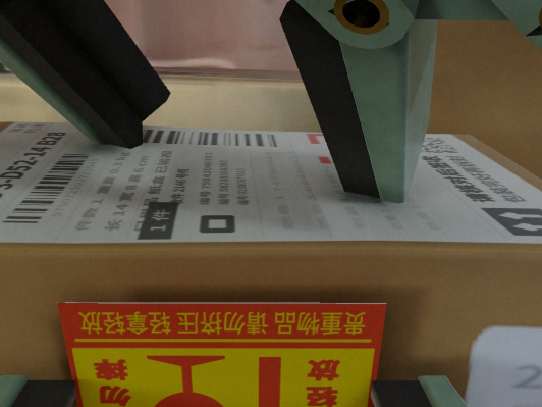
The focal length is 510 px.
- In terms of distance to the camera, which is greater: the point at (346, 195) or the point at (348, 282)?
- the point at (346, 195)
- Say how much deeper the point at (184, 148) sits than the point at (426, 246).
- 48mm
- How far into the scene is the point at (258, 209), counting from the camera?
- 97mm
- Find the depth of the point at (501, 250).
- 85mm
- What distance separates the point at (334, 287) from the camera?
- 85mm
